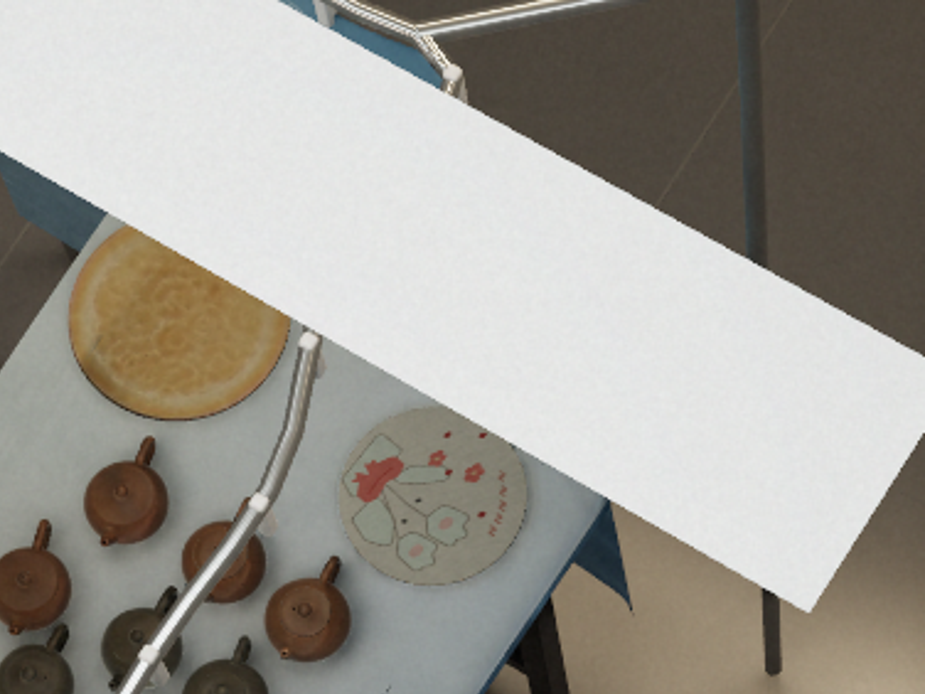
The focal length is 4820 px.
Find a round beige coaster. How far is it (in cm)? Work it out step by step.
Pixel: (412, 471)
Opposite edges: (349, 457), (514, 539)
Size in pixels = sqrt((514 - 349)^2 + (539 - 457)^2) = 184 px
True size: about 17.6 cm
Distance from the camera = focal length * true size / size in pixels = 4820 * 17.6 / 184 = 461.0 cm
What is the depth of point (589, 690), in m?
5.218
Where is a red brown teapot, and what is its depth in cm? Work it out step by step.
Pixel: (338, 638)
Opposite edges: (263, 621), (349, 604)
Size in pixels = sqrt((349 - 263)^2 + (621 - 604)^2) = 88 px
True size: about 8.1 cm
Distance from the camera = focal length * true size / size in pixels = 4820 * 8.1 / 88 = 443.7 cm
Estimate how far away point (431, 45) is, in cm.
348.3
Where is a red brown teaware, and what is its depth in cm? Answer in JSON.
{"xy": [111, 495], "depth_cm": 451.8}
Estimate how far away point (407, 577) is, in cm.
450.4
